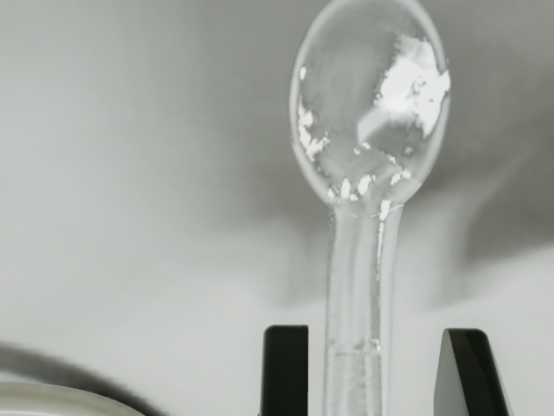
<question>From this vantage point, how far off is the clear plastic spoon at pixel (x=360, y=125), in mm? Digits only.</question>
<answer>134</answer>
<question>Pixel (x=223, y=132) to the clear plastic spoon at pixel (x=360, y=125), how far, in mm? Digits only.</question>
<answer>24</answer>
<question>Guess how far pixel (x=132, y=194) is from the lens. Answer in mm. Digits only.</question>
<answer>144</answer>
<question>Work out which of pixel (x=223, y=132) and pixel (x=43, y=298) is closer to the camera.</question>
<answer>pixel (x=223, y=132)</answer>
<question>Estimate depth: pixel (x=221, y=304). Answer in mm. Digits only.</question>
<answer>158</answer>
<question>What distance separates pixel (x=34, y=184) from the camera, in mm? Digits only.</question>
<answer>143</answer>
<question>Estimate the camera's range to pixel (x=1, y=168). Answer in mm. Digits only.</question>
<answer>142</answer>
